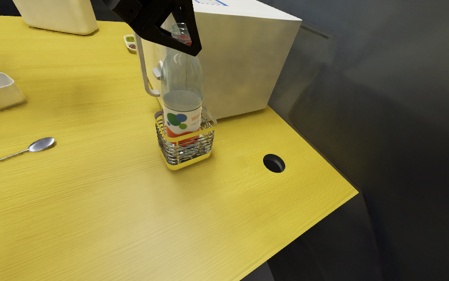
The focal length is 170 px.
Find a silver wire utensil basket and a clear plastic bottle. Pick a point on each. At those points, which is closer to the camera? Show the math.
Silver wire utensil basket: at (175, 164), depth ≈ 36.3 cm
Clear plastic bottle: at (175, 102), depth ≈ 24.8 cm
Comparison: 24.8 < 36.3
Closer to the camera: clear plastic bottle
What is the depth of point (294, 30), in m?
0.38
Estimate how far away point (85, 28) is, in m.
0.69
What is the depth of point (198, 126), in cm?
31.0
